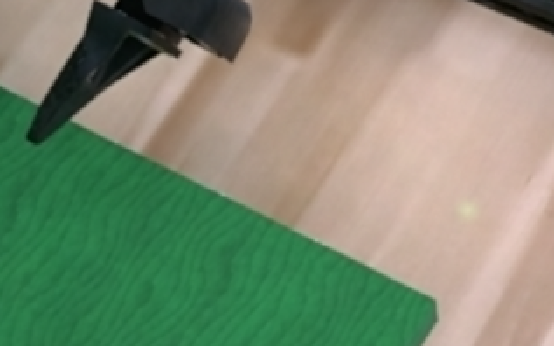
> What is the Euclidean distance between the spot at pixel <484, 184> and the spot at pixel <348, 9> in metres?
approx. 0.13 metres
> How far is the spot at pixel <519, 56> from where the picture was taken in metres?
approx. 1.25 metres
> Roughly how far is the spot at pixel <394, 149> from the spot at pixel <233, 21> in the actual scene in metres?
approx. 0.18 metres
> how far apart the spot at pixel <233, 338> and the spot at pixel <519, 56>
I need it in metres.
approx. 0.25 metres
> Of the spot at pixel <233, 21> and the spot at pixel <348, 9>, which is a longer way from the camera?
the spot at pixel <348, 9>
